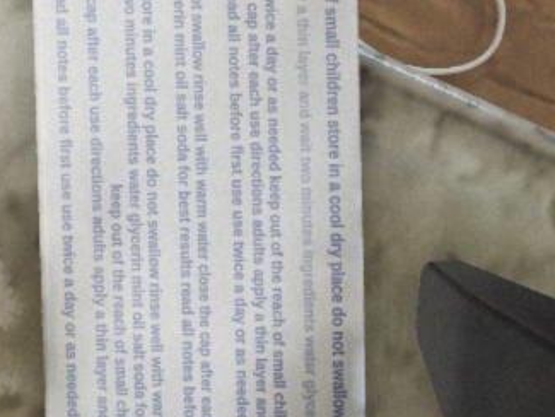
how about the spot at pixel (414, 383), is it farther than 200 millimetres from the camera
No
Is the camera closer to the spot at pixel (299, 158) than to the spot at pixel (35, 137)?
Yes
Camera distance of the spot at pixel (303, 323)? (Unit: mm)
99 millimetres
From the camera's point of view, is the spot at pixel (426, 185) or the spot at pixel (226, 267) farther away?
The spot at pixel (426, 185)
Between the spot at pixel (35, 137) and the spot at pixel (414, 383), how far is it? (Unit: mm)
62 millimetres
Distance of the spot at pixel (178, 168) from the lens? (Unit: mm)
96 millimetres
